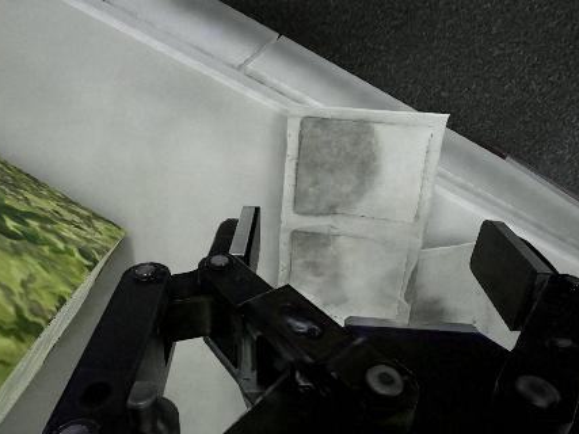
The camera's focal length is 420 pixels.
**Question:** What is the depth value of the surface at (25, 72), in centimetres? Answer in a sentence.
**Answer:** The range from the camera to the surface at (25, 72) is 19.8 cm.

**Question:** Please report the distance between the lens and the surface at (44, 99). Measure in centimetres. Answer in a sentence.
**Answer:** Seen from the camera, the surface at (44, 99) lies at a depth of 20.3 cm.

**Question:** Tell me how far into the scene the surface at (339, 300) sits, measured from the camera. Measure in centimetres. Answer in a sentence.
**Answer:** The surface at (339, 300) lies at roughly 23.9 cm from the camera.

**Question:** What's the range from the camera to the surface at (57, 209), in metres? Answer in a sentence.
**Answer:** Measured from the camera, the surface at (57, 209) is 0.209 m away.

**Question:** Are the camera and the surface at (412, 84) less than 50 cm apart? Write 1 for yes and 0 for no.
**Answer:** 0

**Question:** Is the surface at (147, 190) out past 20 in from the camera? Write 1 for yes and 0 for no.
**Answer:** 0

